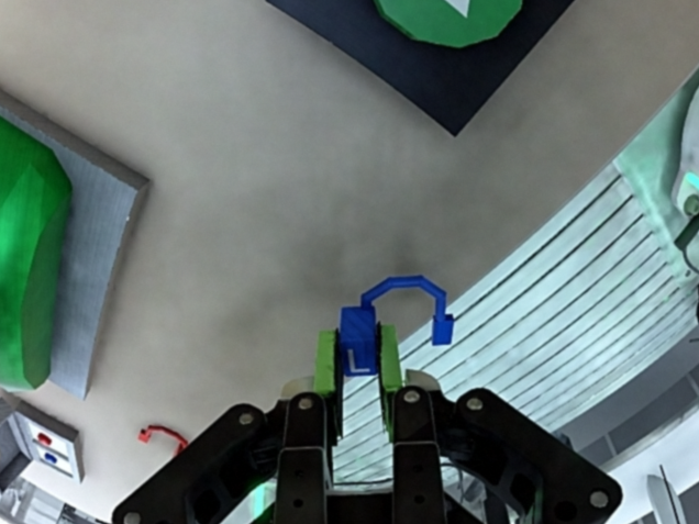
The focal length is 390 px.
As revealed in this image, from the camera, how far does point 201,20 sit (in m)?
0.120

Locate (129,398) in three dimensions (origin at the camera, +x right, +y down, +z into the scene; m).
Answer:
(-0.166, 0.104, 0.251)

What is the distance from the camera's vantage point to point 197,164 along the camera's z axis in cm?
15.3

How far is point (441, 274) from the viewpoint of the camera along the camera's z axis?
18.3cm

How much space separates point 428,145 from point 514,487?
126mm

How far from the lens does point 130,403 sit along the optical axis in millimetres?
255

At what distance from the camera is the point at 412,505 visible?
7.5 centimetres

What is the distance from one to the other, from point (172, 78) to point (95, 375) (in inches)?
8.81

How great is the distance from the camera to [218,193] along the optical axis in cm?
16.1

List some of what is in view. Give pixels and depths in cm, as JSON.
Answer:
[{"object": "grey case", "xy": [43, 436], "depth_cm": 28.6}, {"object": "blue earbud", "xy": [355, 329], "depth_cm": 15.3}]

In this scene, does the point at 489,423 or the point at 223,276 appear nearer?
the point at 489,423

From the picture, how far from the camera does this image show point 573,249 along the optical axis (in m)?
0.347

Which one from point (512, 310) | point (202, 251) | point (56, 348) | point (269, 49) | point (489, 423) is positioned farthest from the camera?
point (512, 310)

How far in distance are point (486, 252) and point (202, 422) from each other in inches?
9.06

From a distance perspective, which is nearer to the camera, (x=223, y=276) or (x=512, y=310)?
(x=223, y=276)

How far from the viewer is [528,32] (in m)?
0.101

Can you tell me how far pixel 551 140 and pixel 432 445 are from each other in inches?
5.09

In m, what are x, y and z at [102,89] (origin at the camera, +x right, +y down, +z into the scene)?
(-0.105, -0.073, 0.132)
